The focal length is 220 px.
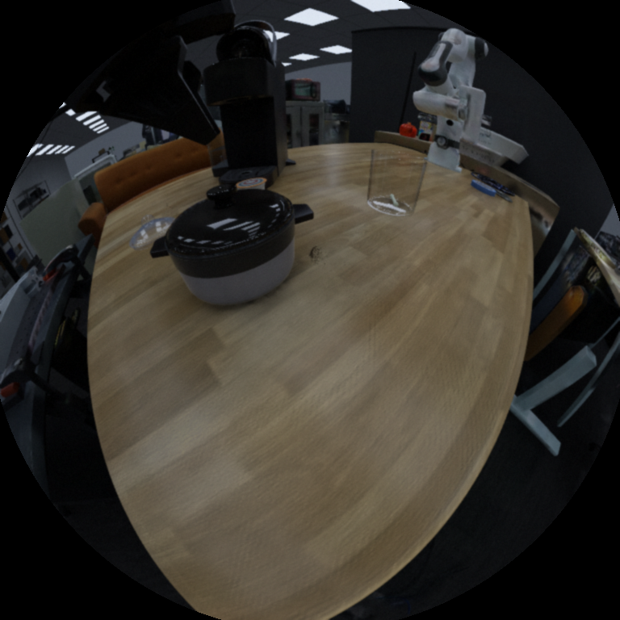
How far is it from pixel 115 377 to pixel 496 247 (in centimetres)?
54.1

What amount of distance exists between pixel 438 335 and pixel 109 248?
21.07 inches

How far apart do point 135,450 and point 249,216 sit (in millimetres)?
199

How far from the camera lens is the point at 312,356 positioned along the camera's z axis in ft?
0.53

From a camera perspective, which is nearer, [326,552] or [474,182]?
[326,552]

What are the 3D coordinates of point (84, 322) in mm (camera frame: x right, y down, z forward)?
(-1693, 94, 1048)

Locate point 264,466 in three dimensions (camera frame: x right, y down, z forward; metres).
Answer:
(-0.028, 0.095, 0.110)

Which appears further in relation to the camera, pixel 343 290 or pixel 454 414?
pixel 343 290

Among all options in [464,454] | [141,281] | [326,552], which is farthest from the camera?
[141,281]

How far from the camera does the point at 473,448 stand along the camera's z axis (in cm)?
10.6

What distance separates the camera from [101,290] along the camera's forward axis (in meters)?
0.22

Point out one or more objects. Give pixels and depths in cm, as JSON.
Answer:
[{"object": "drip tray cover plate", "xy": [237, 173], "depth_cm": 38.9}, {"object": "clear container", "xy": [390, 173], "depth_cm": 26.2}, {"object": "black coffee maker", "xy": [244, 92], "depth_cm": 22.6}, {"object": "grey round pot", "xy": [231, 286], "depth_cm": 16.7}, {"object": "black lid", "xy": [224, 222], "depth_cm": 14.9}]

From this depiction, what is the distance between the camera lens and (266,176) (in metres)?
0.37

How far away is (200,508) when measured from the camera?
8.7 centimetres

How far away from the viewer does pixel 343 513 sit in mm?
90

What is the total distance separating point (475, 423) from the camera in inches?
4.64

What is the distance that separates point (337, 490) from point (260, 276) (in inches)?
6.38

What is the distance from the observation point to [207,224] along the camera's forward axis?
5.89 inches
